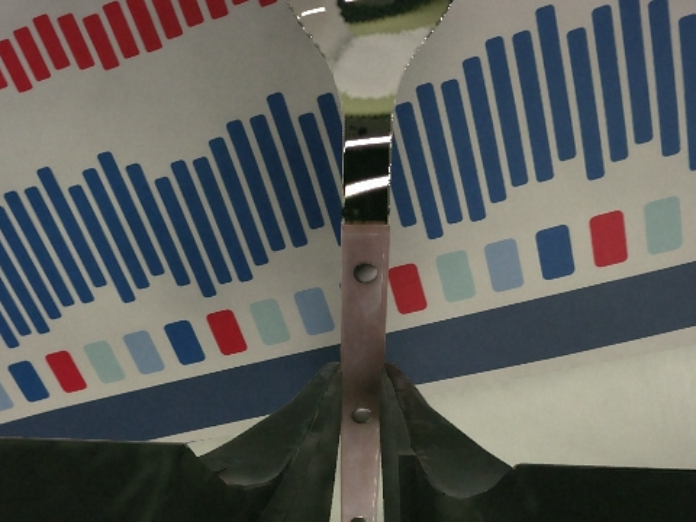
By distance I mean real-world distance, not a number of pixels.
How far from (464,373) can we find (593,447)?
6.8 cm

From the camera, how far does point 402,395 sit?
111mm

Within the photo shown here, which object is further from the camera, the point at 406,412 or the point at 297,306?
the point at 297,306

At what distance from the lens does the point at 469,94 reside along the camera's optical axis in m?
0.162

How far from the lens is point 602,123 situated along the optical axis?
0.161 metres

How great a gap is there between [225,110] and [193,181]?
0.028 m

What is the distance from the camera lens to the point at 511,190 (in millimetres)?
171

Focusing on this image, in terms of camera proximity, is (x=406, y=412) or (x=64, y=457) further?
(x=406, y=412)

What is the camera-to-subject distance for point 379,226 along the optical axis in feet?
0.386

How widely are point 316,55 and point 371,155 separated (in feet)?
0.227

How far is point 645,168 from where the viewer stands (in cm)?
16.4

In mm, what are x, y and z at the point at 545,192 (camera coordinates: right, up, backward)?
(68, 24, -170)

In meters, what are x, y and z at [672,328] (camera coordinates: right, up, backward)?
(0.122, -0.025, -0.183)

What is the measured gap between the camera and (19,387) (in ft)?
0.738

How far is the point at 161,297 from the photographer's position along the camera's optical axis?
20.1 centimetres

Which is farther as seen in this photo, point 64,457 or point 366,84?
point 366,84

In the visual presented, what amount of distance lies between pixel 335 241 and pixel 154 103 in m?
0.077
